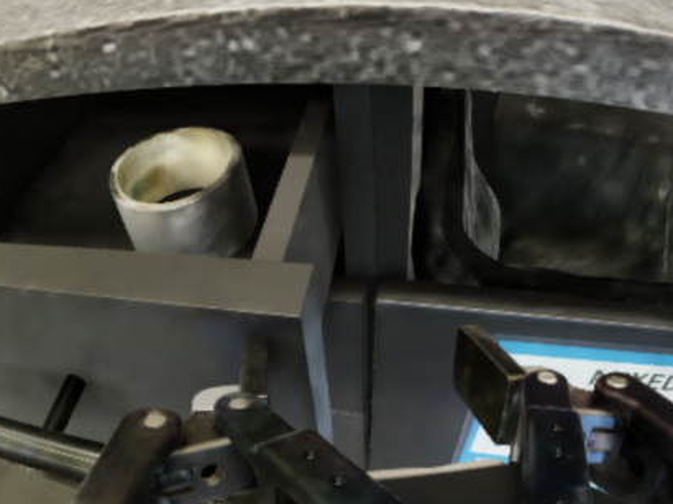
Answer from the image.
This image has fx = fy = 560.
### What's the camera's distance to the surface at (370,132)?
27.2 cm

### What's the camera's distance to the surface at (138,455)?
9.7 cm

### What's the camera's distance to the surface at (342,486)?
8.5 cm

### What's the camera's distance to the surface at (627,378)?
12.8 cm

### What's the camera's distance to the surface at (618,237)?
71.2 cm

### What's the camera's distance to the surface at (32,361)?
20.4 cm

